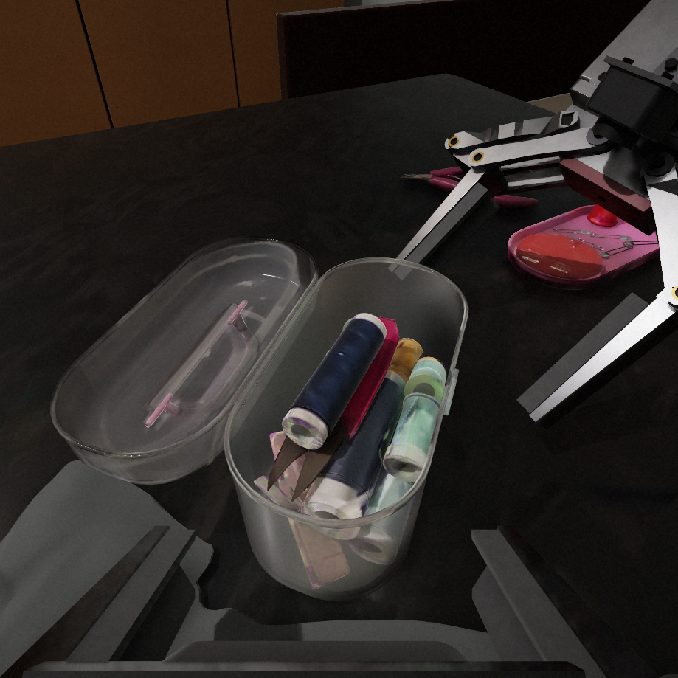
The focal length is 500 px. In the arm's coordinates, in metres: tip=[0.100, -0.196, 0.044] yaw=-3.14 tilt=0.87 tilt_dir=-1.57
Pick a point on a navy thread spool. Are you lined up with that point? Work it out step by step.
Navy thread spool: pixel (367, 338)
Where the gripper would land if lowered straight down: (333, 573)
Error right in the image ≈ 0.012 m
Error up in the image ≈ 0.070 m
Image right, in the arm's axes = (cos(yaw), sin(yaw)) = (cos(-3.14), sin(-3.14)) = (-1.000, -0.002)
Image up, in the arm's axes = (-sin(yaw), cos(yaw)) = (0.002, -1.000)
Move = error right × image right + error up × image up = 0.012 × (-1.000, -0.002) + 0.070 × (0.002, -1.000) = (-0.012, -0.070) m
Goal = tip + move = (0.100, -0.196) + (-0.012, -0.070) = (0.088, -0.266) m
Distance to move = √((-0.012)² + (-0.070)²) = 0.071 m
Lined up (within 0.02 m)? 0.071 ≥ 0.02, so no
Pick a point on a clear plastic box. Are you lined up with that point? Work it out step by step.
Clear plastic box: pixel (214, 344)
Where the gripper would land if lowered straight down: (333, 573)
Error right in the image ≈ -0.053 m
Error up in the image ≈ 0.082 m
Image right, in the arm's axes = (cos(yaw), sin(yaw)) = (cos(-3.14), sin(-3.14)) = (-1.000, -0.002)
Image up, in the arm's axes = (-sin(yaw), cos(yaw)) = (0.002, -1.000)
Move = error right × image right + error up × image up = -0.053 × (-1.000, -0.002) + 0.082 × (0.002, -1.000) = (0.053, -0.082) m
Goal = tip + move = (0.100, -0.196) + (0.053, -0.082) = (0.153, -0.278) m
Distance to move = √(0.053² + (-0.082)²) = 0.098 m
Lined up (within 0.02 m)? 0.098 ≥ 0.02, so no
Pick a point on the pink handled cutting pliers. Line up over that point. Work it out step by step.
Pink handled cutting pliers: pixel (442, 181)
Where the gripper would land if lowered straight down: (333, 573)
Error right in the image ≈ 0.083 m
Error up in the image ≈ 0.300 m
Image right, in the arm's axes = (cos(yaw), sin(yaw)) = (cos(-3.14), sin(-3.14)) = (-1.000, -0.002)
Image up, in the arm's axes = (-sin(yaw), cos(yaw)) = (0.002, -1.000)
Move = error right × image right + error up × image up = 0.083 × (-1.000, -0.002) + 0.300 × (0.002, -1.000) = (-0.082, -0.300) m
Goal = tip + move = (0.100, -0.196) + (-0.082, -0.300) = (0.018, -0.496) m
Distance to move = √((-0.082)² + (-0.300)²) = 0.311 m
Lined up to begin with (within 0.02 m)? 0.311 ≥ 0.02, so no
